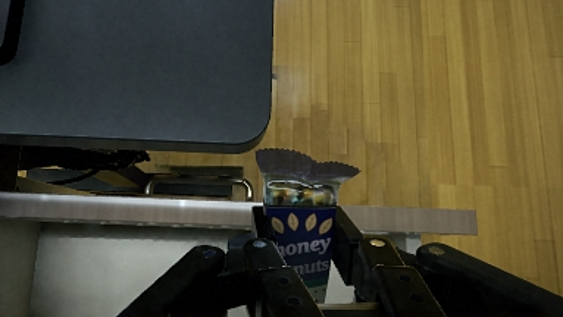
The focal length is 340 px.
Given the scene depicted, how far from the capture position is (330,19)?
124.4 cm

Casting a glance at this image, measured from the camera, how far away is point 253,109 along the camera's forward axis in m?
0.204

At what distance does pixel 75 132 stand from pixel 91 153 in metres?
0.137

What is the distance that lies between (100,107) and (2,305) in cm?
24.0

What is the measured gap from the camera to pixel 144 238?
34.7 centimetres

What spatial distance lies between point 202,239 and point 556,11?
154.3 centimetres

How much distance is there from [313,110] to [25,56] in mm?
1004

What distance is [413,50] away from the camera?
1.260m

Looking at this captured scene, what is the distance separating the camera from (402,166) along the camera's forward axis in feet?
3.797

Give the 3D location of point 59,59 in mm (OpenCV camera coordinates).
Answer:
(-137, -60, 193)

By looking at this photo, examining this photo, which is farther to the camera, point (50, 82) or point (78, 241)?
point (78, 241)

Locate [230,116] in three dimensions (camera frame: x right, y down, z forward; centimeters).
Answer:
(-3.3, -2.4, 20.1)

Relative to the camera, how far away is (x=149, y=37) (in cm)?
20.5

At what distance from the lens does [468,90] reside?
4.108 ft

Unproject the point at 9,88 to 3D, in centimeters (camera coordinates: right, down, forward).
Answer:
(-16.5, -4.2, 18.4)

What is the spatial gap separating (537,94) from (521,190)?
33.3 centimetres

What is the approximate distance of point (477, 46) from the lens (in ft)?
4.249

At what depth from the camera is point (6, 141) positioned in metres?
0.192

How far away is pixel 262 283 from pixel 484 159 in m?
1.275
